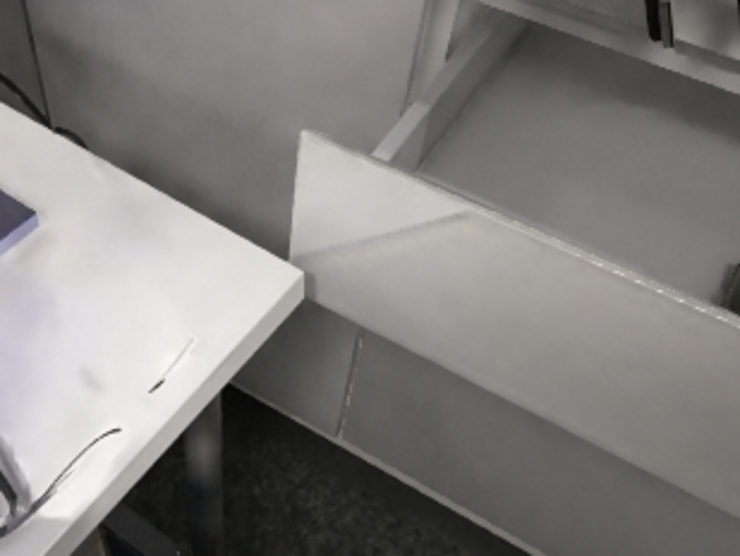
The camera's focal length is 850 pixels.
How far is pixel x=68, y=389 from pixel x=379, y=482? Reply in plain English. Answer: A string stretched from pixel x=68, y=389 to pixel x=379, y=482 would measure 87.3 centimetres.
Which has the larger distance to the camera, pixel x=379, y=482 or pixel x=255, y=82? Reply in plain English. Answer: Measured from the camera, the farther of pixel x=379, y=482 and pixel x=255, y=82 is pixel x=379, y=482.
How far apart, point to point, are pixel x=255, y=444 and pixel x=118, y=154? Reply in plain English. Answer: The segment joining pixel x=255, y=444 and pixel x=118, y=154 has a length of 53.3 centimetres.
So how far away from us is pixel x=255, y=444 in this picture? Reply in plain English. Answer: Relative to the camera, pixel x=255, y=444 sits at a depth of 131.7 centimetres.
Which of the two, pixel x=68, y=389 or pixel x=118, y=154, is further from the camera? Reply in plain English. Answer: Depth comparison of pixel x=68, y=389 and pixel x=118, y=154: the farther is pixel x=118, y=154.
From the camera's viewpoint, is pixel x=221, y=195 closer in than pixel x=513, y=77? (Y/N) Answer: N
